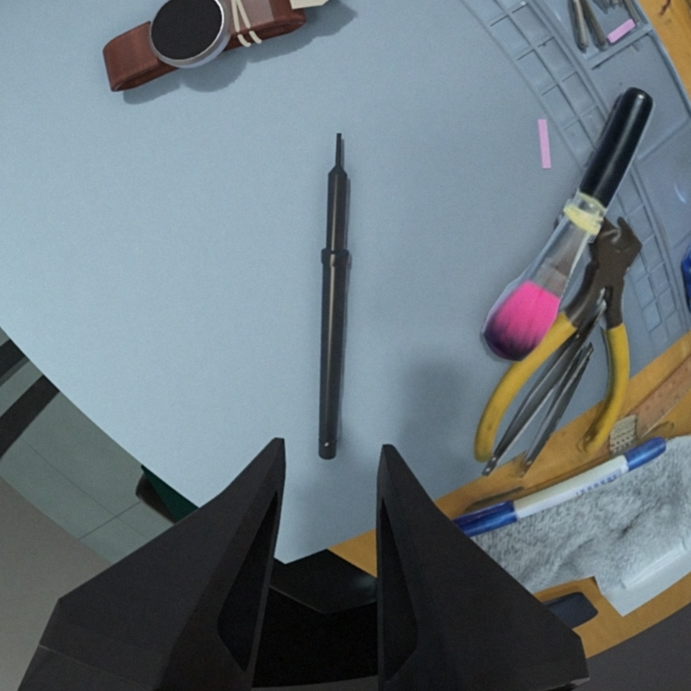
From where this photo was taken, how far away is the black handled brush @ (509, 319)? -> It's about 5.2 inches away.
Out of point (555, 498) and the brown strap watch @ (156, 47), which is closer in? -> The closer one is the brown strap watch @ (156, 47).
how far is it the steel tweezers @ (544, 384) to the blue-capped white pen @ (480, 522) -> Around 3.7 inches, point to point.
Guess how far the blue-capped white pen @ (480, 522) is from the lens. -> That's 7.9 inches.
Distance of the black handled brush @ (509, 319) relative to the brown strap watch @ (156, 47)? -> 5.9 inches or so.
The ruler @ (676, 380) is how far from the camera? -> Maybe 6.6 inches.
